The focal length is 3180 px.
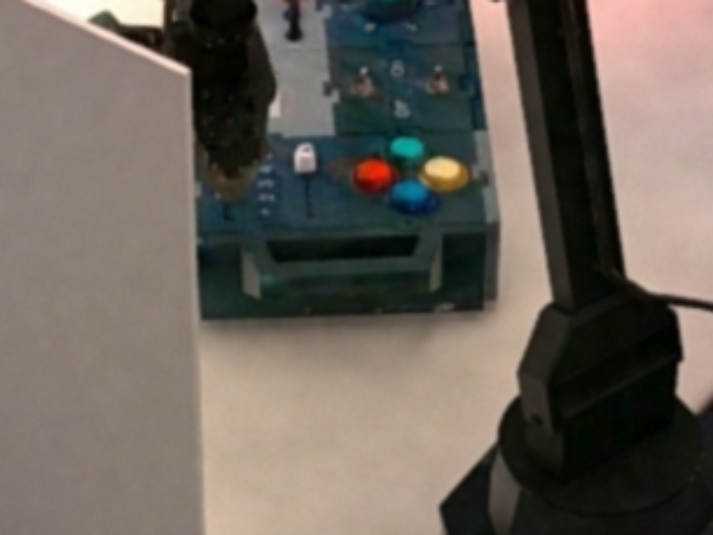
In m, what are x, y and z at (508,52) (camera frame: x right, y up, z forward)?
(0.118, 0.167, 2.478)

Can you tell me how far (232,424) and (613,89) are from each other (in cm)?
46.1

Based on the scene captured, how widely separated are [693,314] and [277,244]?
11.96 inches

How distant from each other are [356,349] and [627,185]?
0.268 metres

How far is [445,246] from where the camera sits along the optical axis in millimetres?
2207

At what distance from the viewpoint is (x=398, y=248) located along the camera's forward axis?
86.84 inches

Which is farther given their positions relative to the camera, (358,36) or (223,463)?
(358,36)

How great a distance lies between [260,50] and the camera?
6.987ft

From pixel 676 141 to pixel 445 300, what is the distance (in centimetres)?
26.6

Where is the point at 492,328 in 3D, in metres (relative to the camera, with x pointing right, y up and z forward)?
(0.096, -0.043, 2.246)

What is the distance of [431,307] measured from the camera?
7.363 feet

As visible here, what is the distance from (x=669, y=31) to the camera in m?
2.499

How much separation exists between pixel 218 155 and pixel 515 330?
11.53 inches

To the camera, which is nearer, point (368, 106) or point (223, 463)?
point (223, 463)

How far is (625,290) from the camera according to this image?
6.017ft

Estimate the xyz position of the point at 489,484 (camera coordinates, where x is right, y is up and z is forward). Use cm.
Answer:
(8.3, -13.5, 198.3)

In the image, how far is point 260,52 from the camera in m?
2.128

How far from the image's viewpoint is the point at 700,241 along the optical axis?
231.5 cm

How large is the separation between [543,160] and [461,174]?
17.68 inches

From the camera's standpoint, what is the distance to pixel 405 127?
7.492 feet

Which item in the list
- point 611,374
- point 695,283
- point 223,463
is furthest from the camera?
point 695,283

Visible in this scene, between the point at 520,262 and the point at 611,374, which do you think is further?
the point at 520,262

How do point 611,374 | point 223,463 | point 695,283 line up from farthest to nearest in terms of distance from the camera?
1. point 695,283
2. point 223,463
3. point 611,374
